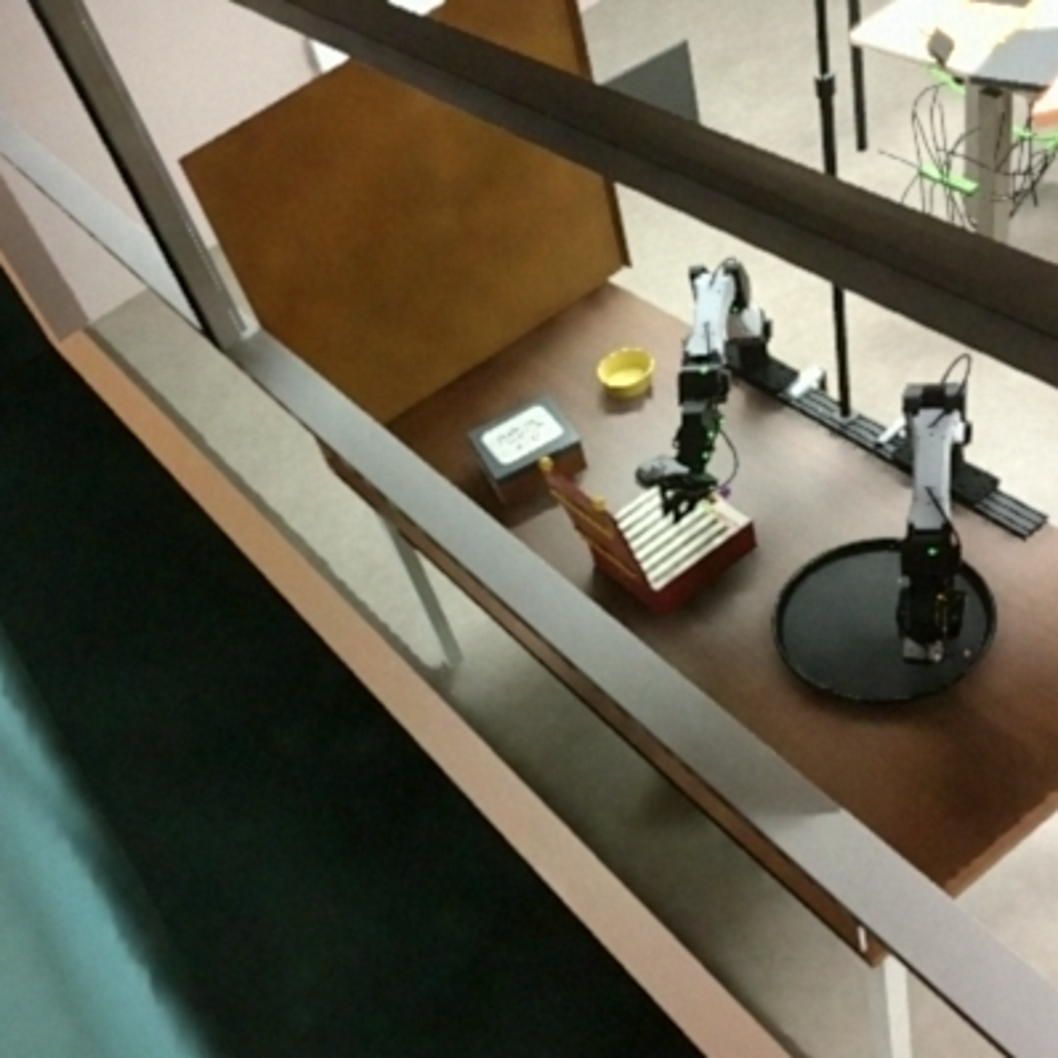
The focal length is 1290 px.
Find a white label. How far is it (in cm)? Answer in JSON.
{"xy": [522, 429], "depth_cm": 267.3}
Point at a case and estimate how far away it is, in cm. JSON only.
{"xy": [716, 551], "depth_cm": 234.4}
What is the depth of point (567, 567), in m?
2.514
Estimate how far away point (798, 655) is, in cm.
222.1
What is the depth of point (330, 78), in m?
2.433
